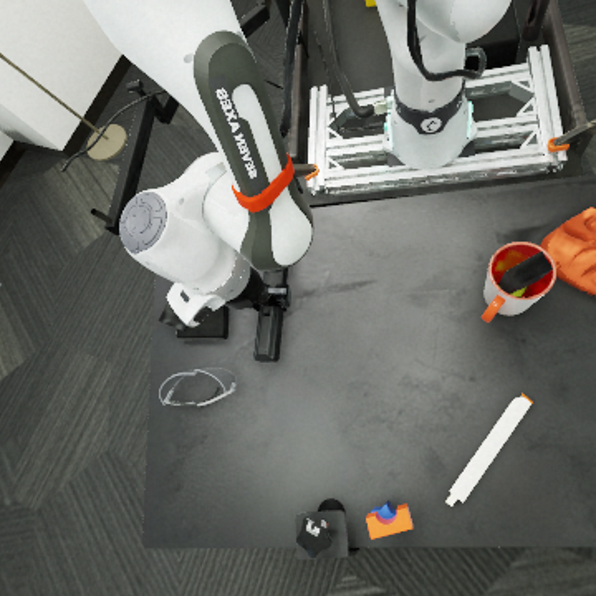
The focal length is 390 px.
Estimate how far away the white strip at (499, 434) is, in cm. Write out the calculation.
Physical size ≈ 19.2 cm
Edges: (456, 496), (526, 396)
Apparent size = √((526 − 456)² + (496 − 396)²) = 122 px
Depth = focal length × physical size / apparent size = 390 × 19.2 / 122 = 61.4 cm
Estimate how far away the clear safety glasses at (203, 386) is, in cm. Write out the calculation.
Physical size ≈ 14.8 cm
Edges: (161, 386), (236, 386)
Apparent size = 236 − 161 = 75 px
Depth = focal length × physical size / apparent size = 390 × 14.8 / 75 = 77.0 cm
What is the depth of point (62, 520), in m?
1.549
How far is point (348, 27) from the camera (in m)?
0.970
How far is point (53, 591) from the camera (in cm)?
146.8
